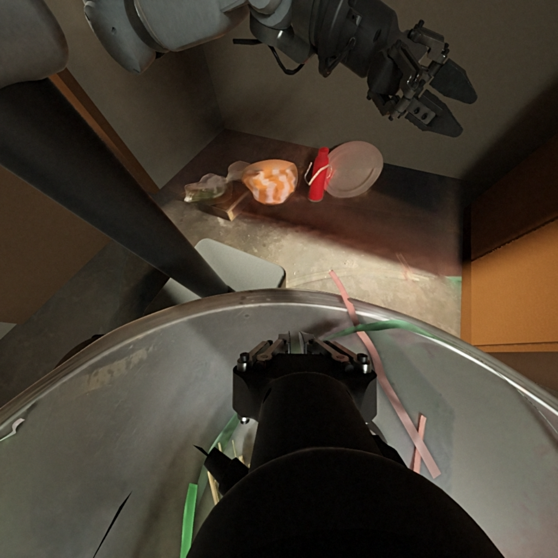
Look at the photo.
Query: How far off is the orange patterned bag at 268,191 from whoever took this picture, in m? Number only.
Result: 1.374
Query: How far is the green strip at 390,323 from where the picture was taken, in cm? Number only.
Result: 23.9
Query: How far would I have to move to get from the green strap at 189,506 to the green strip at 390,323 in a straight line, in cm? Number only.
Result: 31.0
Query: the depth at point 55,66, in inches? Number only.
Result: 8.1
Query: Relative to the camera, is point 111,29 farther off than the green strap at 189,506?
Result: yes
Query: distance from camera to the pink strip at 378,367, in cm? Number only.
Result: 22.8
